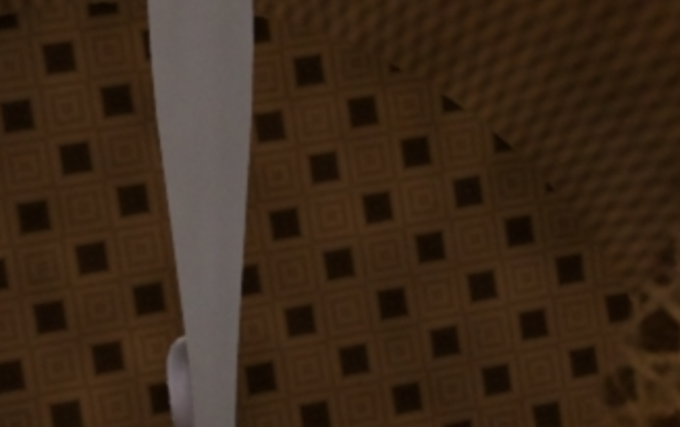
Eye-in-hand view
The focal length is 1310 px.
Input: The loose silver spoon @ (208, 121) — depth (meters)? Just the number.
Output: 0.227
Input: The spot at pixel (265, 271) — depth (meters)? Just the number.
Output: 0.362
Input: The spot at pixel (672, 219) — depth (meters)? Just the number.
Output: 0.386
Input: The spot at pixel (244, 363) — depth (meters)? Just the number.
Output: 0.361
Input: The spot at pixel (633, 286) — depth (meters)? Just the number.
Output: 0.393
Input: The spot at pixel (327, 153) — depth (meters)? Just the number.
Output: 0.366
